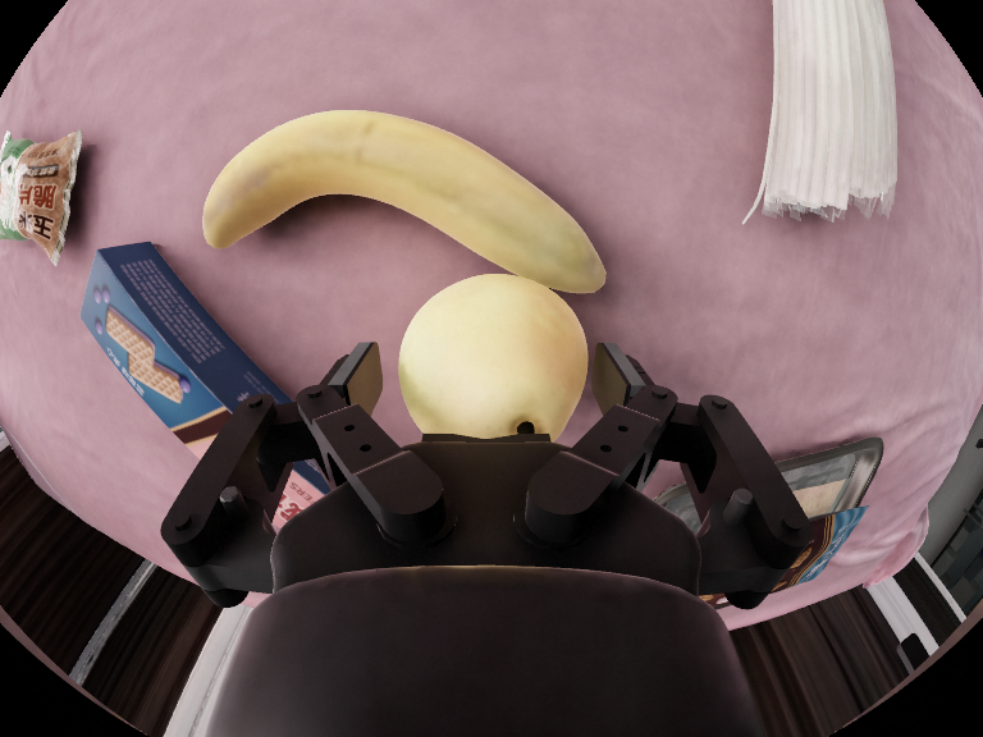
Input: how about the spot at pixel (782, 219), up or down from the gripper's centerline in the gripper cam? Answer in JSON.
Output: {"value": "up"}
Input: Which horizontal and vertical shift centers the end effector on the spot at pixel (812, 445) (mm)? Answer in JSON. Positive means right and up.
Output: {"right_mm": 249, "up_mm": -87}
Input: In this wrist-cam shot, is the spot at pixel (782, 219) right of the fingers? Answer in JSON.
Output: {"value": true}
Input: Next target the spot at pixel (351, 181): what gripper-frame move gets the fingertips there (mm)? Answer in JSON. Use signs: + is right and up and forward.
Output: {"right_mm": -53, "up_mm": 72, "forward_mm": 9}
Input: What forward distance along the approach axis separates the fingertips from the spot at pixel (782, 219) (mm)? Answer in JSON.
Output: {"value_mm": 38}
